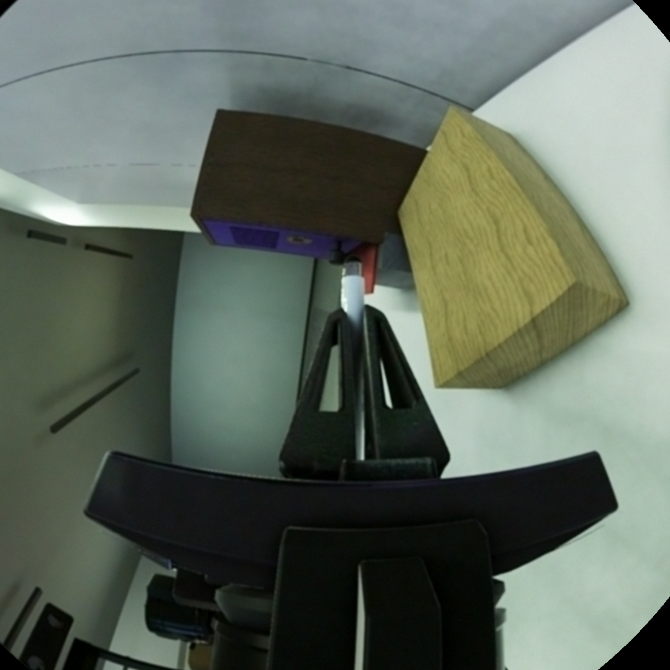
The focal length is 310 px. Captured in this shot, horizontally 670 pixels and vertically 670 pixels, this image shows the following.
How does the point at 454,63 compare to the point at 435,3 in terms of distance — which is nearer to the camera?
the point at 435,3

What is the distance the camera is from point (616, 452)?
0.138 metres

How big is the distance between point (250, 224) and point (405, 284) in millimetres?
247

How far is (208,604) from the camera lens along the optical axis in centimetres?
14.1

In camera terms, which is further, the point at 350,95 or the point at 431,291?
the point at 350,95

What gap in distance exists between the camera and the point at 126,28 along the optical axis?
6.08 inches

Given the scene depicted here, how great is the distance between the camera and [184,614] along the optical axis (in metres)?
0.169

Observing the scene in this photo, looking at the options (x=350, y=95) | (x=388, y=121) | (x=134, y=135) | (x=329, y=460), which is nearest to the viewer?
(x=329, y=460)

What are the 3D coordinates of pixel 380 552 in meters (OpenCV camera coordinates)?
(0.006, 0.028, 0.033)

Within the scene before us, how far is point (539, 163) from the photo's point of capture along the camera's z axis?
0.217 meters

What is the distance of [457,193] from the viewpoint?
230mm

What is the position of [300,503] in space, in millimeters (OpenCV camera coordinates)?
(-5, 27, 45)

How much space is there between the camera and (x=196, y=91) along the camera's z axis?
307 mm

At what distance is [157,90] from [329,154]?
0.902 feet

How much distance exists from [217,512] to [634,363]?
0.769 feet

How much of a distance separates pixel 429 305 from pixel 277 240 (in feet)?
0.760

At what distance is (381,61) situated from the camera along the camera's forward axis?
24.5 centimetres
